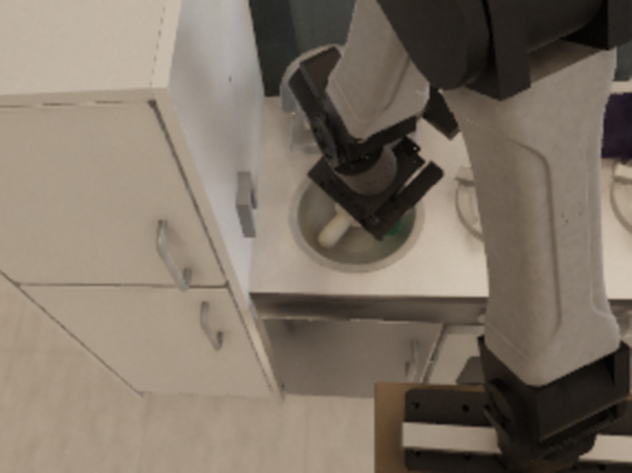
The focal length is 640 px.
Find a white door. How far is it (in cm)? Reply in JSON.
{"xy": [36, 199], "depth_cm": 57.5}
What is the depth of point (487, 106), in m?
0.297
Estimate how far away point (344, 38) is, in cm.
84.3
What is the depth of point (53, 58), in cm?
45.2
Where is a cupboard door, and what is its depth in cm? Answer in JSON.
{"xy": [329, 372], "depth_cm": 100.4}
